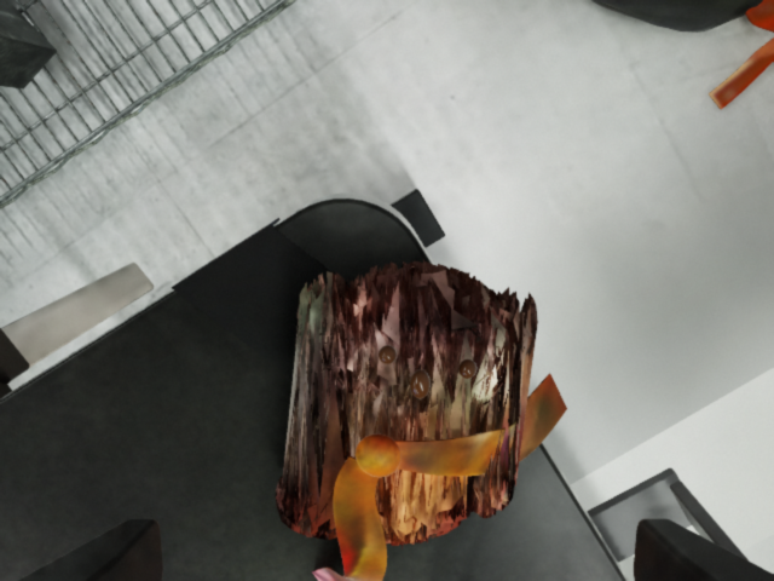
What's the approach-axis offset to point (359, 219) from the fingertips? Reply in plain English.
Along the gripper's pointing direction, point (359, 219) lies ahead of the fingertips by 1.8 in.

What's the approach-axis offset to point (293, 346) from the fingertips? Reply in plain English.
Along the gripper's pointing direction, point (293, 346) lies ahead of the fingertips by 1.9 in.

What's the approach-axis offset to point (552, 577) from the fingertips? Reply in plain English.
Along the gripper's pointing direction, point (552, 577) lies ahead of the fingertips by 1.9 in.

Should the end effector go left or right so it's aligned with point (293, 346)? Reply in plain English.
Relative to my fingers, point (293, 346) is on my left.

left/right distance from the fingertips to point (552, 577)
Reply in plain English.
To line the gripper up with point (552, 577), it needs to move 1.5 in to the right.

